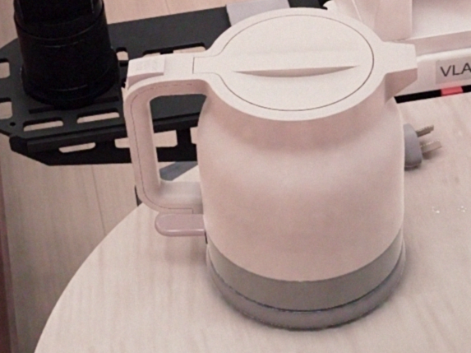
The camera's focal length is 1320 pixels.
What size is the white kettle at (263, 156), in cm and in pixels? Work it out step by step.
Actual size ≈ 20.1 cm
Edge pixels: (250, 299), (278, 10)
Size in the image = √((278 - 250)² + (299 - 10)²) = 290 px
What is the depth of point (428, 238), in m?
0.980
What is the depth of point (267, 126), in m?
0.827
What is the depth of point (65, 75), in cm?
115.3
